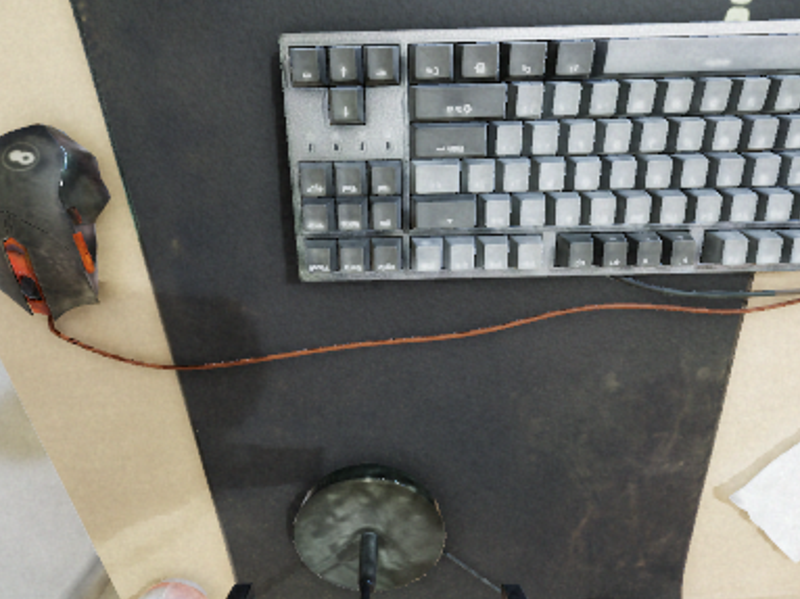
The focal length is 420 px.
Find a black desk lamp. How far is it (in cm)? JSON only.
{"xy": [389, 543], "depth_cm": 33.2}
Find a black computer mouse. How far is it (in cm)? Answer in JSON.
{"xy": [11, 220], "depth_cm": 23.2}
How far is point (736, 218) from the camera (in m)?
0.227
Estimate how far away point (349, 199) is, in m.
0.233
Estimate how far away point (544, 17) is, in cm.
22.6
